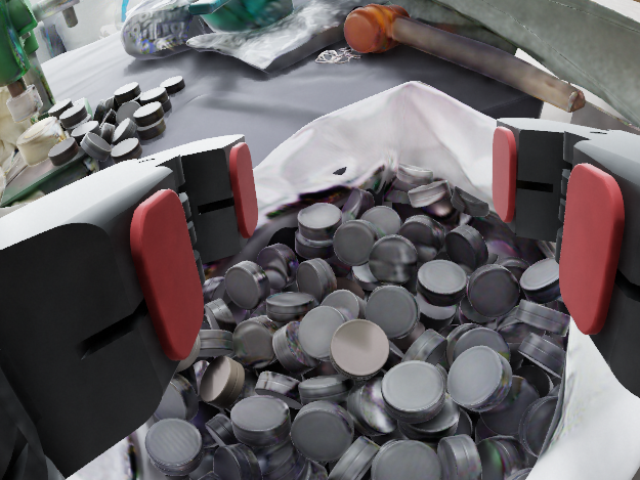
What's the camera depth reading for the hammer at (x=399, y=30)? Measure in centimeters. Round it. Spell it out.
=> Forty-four centimetres.
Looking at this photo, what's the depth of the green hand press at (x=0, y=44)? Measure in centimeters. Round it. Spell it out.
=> Twenty-eight centimetres.
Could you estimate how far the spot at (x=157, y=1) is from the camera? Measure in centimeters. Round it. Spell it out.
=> Fifty-seven centimetres.
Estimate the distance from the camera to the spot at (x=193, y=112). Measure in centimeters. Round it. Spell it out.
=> Forty-three centimetres.
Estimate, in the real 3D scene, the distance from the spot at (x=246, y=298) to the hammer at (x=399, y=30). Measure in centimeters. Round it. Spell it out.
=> Thirty-seven centimetres.
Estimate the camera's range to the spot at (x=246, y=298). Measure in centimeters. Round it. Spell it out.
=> Twenty-eight centimetres.
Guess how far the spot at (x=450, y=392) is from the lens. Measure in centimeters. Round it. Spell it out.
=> Nineteen centimetres.
